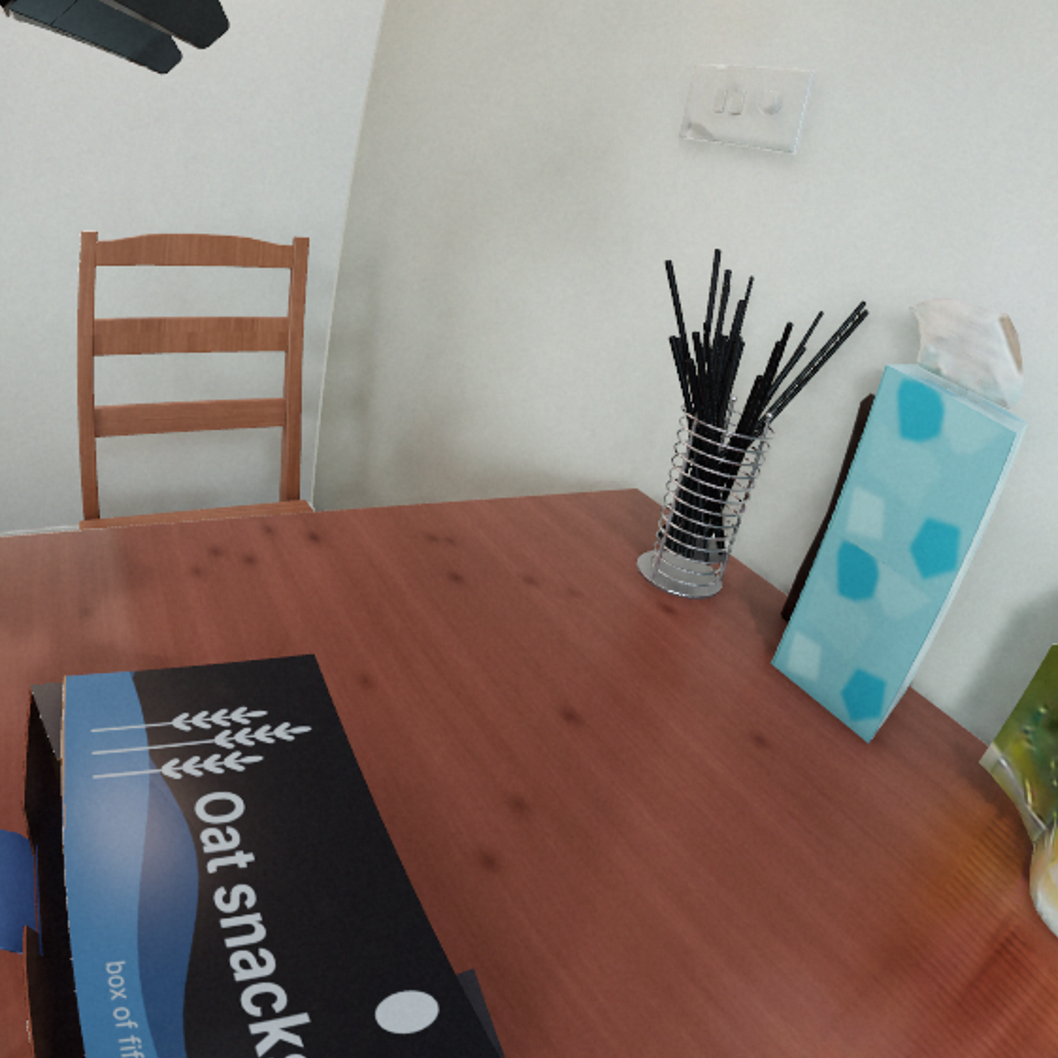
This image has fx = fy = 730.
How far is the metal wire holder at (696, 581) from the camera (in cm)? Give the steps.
Actual size ≈ 19.1 cm
Edge pixels: (670, 593), (736, 396)
Apparent size = √((736 − 670)² + (593 − 396)²) = 208 px
Distance from the camera = focal length × actual size / apparent size = 730 × 19.1 / 208 = 67.0 cm
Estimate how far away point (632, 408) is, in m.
0.886
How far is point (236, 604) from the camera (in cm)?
50.1
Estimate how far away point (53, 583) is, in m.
0.464
